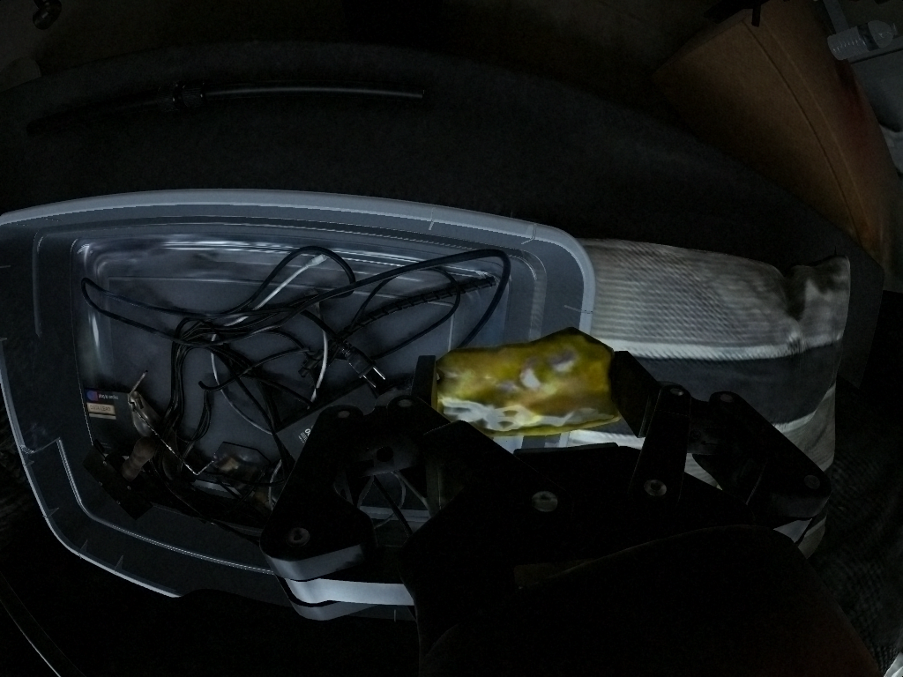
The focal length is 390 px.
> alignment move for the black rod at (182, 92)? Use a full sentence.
Centering the claw on the black rod at (182, 92) means moving it 30.5 cm left and 20.6 cm up.
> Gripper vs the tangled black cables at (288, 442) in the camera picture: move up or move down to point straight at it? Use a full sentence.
To aim directly at the tangled black cables at (288, 442), the end effector must shift, in its own camera frame, down.
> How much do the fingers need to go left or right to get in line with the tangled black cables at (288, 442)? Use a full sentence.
To be in line with the tangled black cables at (288, 442), the fingertips should slide 19.5 cm left.
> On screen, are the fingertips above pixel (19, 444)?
Yes.
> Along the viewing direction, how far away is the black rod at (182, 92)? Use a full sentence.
The black rod at (182, 92) is at a depth of 27.0 cm.
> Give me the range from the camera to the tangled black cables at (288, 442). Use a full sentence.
The distance from the camera to the tangled black cables at (288, 442) comes out to 35.6 cm.
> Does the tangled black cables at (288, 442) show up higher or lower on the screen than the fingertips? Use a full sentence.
The tangled black cables at (288, 442) is lower in the picture.
